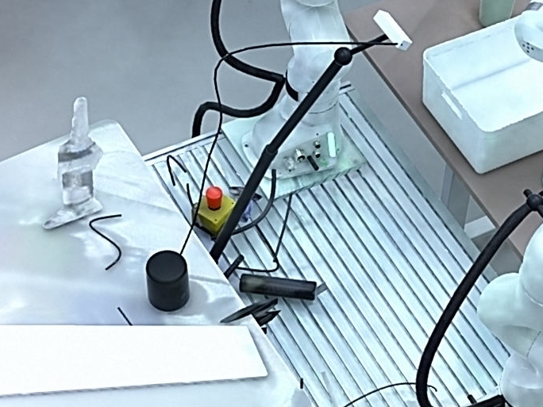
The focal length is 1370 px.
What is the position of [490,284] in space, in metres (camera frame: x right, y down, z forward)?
(0.368, 0.136, 2.294)

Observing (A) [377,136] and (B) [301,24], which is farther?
(A) [377,136]

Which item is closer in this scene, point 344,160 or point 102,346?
point 102,346

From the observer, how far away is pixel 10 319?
101.93 inches

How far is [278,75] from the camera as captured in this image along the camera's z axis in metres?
2.839

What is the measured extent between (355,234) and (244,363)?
468 millimetres

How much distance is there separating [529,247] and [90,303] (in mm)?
927

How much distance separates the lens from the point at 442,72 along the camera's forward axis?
285.5cm

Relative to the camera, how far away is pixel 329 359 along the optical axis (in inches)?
104.57

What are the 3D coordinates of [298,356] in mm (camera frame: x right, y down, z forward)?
(52, 298, 2660)

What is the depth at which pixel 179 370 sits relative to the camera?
98.80 inches

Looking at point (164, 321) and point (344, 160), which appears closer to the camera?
point (164, 321)

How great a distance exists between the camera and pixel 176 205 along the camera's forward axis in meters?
2.902

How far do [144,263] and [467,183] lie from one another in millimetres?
666

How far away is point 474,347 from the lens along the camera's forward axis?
2.677m

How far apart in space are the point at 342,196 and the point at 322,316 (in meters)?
0.314

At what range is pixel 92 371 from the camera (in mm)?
2507
